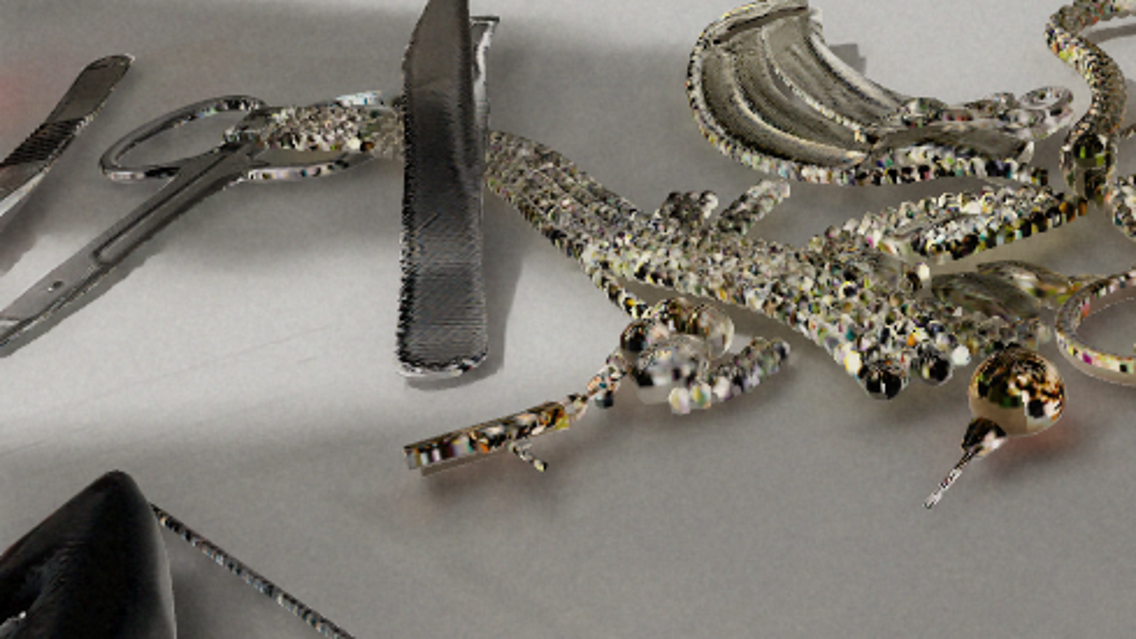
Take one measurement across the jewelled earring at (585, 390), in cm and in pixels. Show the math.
True size ~ 3.5 cm
Opposite edges: (405, 459), (731, 336)
Size in pixels = sqrt((731 - 405)**2 + (459 - 336)**2) = 348 px
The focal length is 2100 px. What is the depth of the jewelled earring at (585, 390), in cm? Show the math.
Depth = focal length * true size / size in pixels = 2100 * 3.5 / 348 = 21.1 cm
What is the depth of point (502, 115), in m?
0.291
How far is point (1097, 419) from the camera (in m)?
0.189
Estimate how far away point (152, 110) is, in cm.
32.1
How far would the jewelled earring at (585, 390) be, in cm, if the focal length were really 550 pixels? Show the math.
Depth = focal length * true size / size in pixels = 550 * 3.5 / 348 = 5.5 cm
